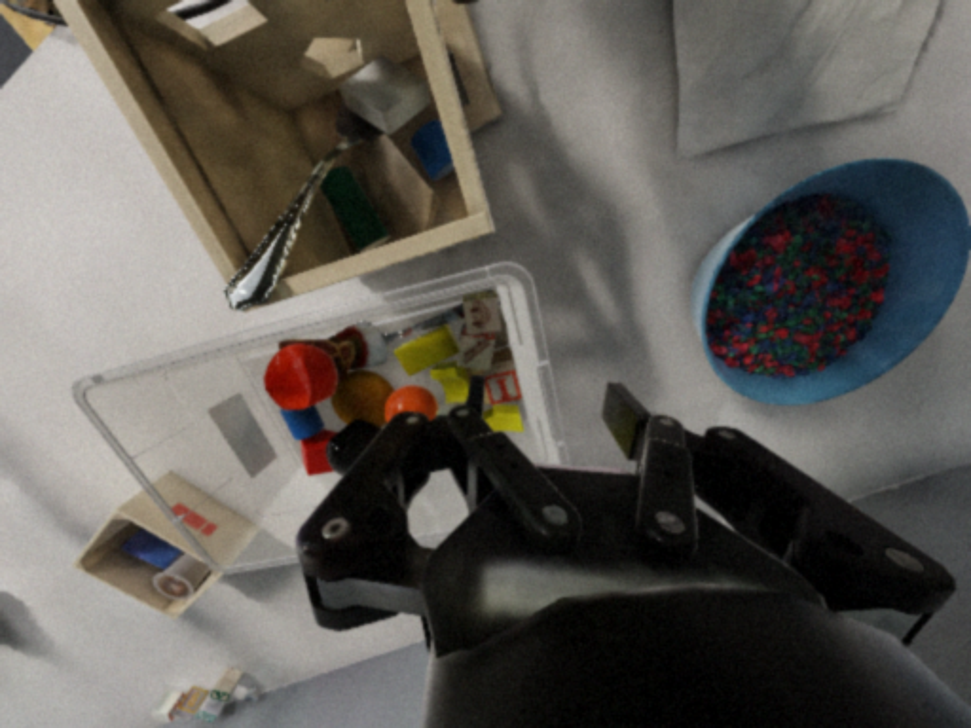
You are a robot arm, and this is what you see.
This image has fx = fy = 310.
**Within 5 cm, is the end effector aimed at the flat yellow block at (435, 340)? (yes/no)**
No

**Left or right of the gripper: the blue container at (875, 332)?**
Right

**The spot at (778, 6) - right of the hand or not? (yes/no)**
Yes

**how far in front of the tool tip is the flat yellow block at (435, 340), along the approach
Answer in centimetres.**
12.9 cm

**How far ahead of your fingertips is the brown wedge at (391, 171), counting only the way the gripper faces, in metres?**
0.101 m

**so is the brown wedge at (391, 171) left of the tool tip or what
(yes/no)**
Yes

